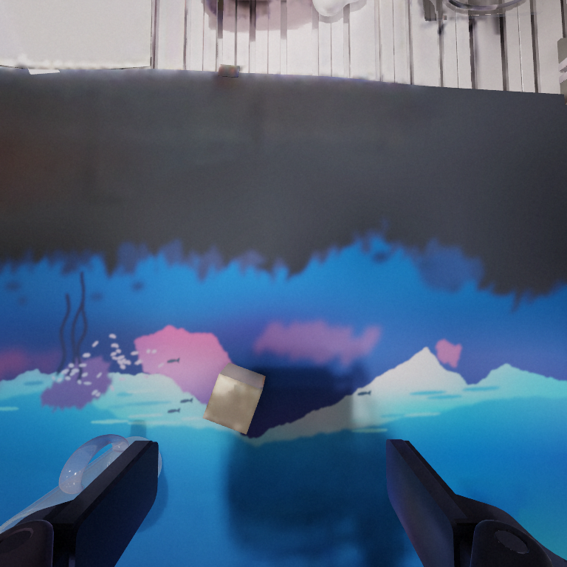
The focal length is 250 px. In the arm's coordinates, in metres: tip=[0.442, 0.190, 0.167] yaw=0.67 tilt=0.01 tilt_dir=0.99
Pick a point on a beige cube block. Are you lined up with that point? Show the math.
Beige cube block: pixel (223, 407)
Where the gripper would land: (278, 346)
Gap right in the image ≈ -0.060 m
Gap up in the image ≈ -0.056 m
Image right, in the arm's axes = (cos(yaw), sin(yaw)) = (cos(0.67), sin(0.67)) = (0.784, 0.621)
Image up, in the arm's axes = (-sin(yaw), cos(yaw)) = (-0.621, 0.784)
Move = gap right × image right + gap up × image up = -0.060 × (0.784, 0.621) + (-0.056) × (-0.621, 0.784) = (-0.012, -0.081) m
Goal = tip + move = (0.442, 0.190) + (-0.012, -0.081) = (0.430, 0.109) m
Length of the move = √((-0.012)² + (-0.081)²) = 0.082 m
Lined up (within 0.02 m)? 0.082 ≥ 0.02, so no
